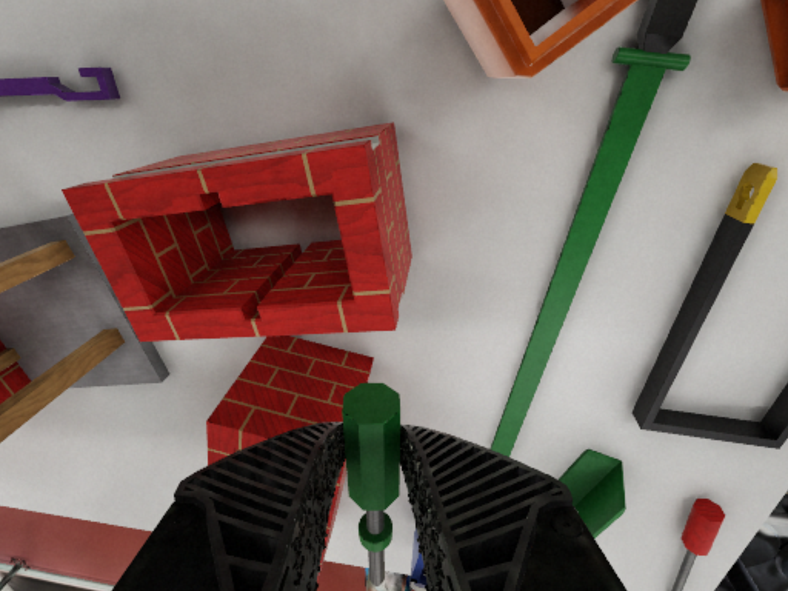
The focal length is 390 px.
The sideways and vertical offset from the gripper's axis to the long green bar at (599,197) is four inches to the right and three inches up.
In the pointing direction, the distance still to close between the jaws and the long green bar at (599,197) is three inches.
